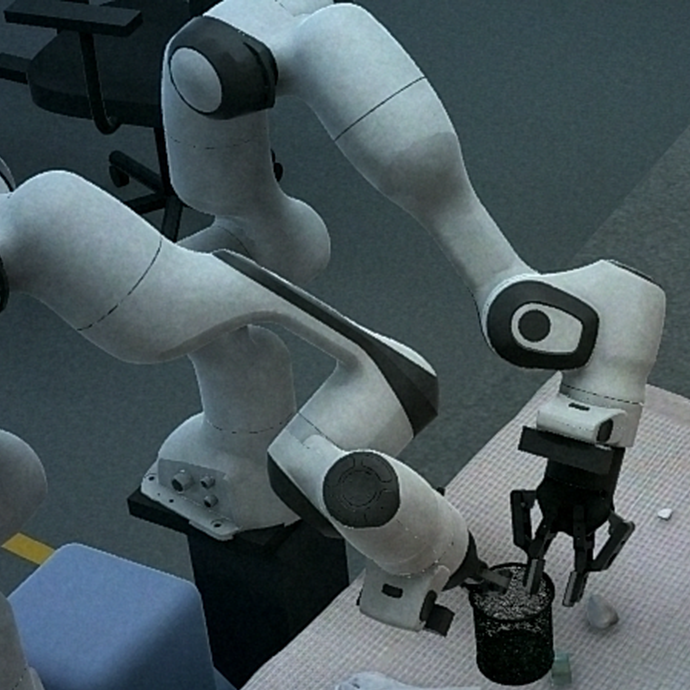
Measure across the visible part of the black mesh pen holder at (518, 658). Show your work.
Actual size ≈ 13.1 cm
Edges: (511, 562), (511, 686)
Size in pixels = 686 - 562 = 124 px
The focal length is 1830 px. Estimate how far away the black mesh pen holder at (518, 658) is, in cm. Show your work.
Distance = focal length × actual size / size in pixels = 1830 × 13.1 / 124 = 193.3 cm
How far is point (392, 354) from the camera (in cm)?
167.4
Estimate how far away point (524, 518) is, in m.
1.89
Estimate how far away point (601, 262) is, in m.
1.84
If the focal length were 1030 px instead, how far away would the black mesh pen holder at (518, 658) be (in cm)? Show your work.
Distance = focal length × actual size / size in pixels = 1030 × 13.1 / 124 = 108.8 cm
